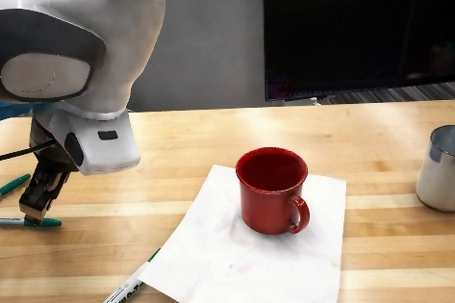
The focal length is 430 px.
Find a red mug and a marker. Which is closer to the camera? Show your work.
Red mug: at (261, 210), depth ≈ 53.5 cm
Marker: at (11, 222), depth ≈ 60.2 cm
Comparison: 53.5 < 60.2
Closer to the camera: red mug
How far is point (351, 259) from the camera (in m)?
0.531
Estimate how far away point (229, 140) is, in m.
0.737
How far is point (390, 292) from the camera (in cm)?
49.1
